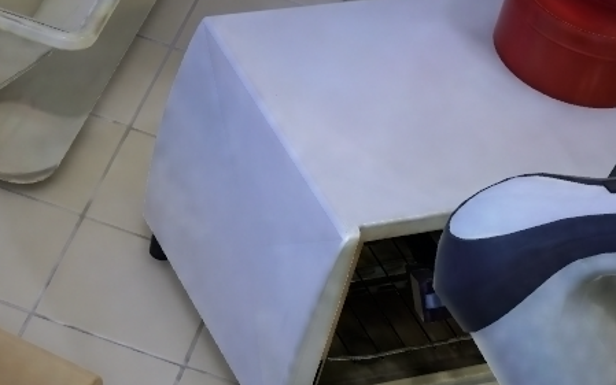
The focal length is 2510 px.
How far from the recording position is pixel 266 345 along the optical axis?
64.84 inches

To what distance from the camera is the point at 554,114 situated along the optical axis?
1695 millimetres

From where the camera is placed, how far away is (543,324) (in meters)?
1.347

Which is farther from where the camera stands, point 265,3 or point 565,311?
point 265,3

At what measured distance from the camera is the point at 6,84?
184.4 centimetres

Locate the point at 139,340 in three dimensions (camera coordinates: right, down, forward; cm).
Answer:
(-11.7, 10.3, 173.6)

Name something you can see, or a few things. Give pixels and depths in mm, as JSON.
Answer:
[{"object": "red container", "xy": [578, 39], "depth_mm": 1673}]

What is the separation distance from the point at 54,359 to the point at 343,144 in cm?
23.4

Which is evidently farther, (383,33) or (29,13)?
(29,13)

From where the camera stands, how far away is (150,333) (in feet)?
5.721

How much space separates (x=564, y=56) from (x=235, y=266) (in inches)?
10.32

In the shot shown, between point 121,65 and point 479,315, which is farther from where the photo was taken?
point 121,65

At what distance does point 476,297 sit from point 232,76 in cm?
36.7

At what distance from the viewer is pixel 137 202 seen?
1844mm

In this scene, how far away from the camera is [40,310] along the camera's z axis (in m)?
1.737

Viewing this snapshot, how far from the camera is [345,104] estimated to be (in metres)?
1.651

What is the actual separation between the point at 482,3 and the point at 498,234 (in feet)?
1.498

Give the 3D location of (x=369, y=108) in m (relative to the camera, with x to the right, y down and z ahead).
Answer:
(0.041, -0.055, 1.654)
